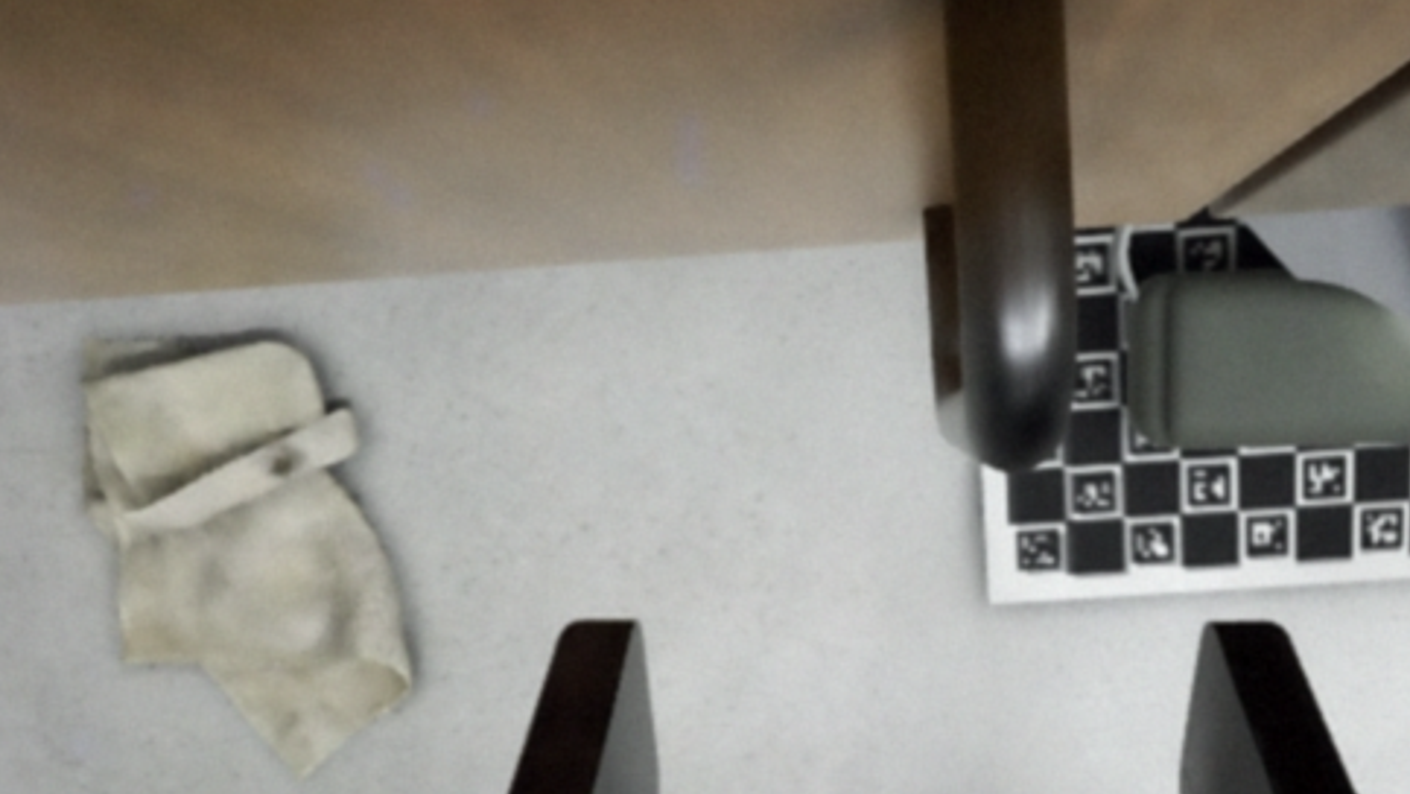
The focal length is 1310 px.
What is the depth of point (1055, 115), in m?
0.085
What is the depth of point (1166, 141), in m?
0.150
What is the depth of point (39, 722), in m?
0.750
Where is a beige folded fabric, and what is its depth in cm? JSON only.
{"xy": [267, 608], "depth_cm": 71.4}
